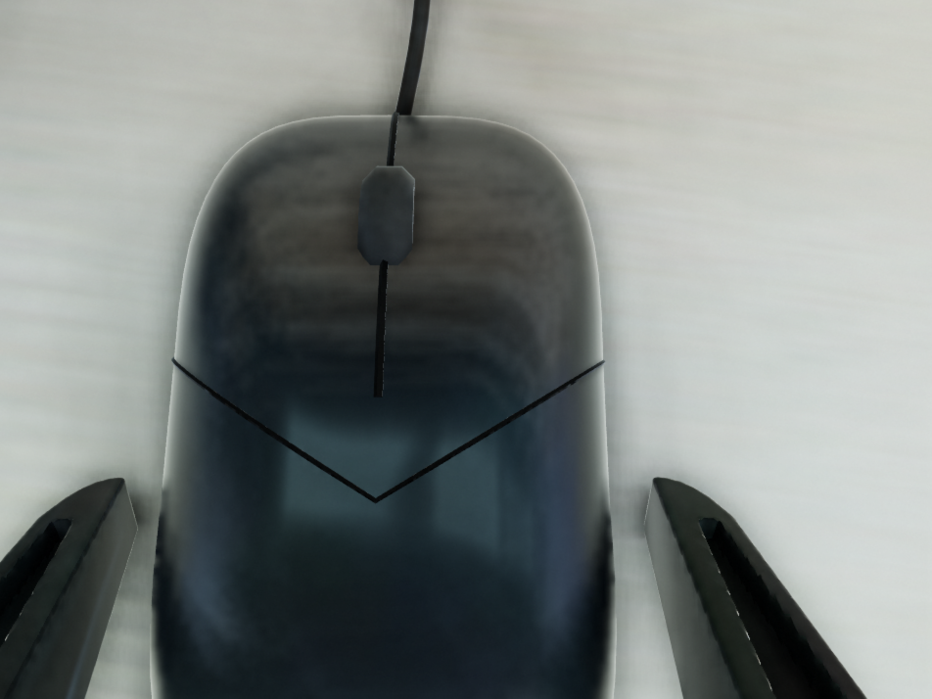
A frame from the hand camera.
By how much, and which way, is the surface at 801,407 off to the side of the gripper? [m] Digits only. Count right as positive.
+0.056
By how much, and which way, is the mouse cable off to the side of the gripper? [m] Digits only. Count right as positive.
+0.003
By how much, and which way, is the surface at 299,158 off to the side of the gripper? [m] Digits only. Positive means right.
-0.011
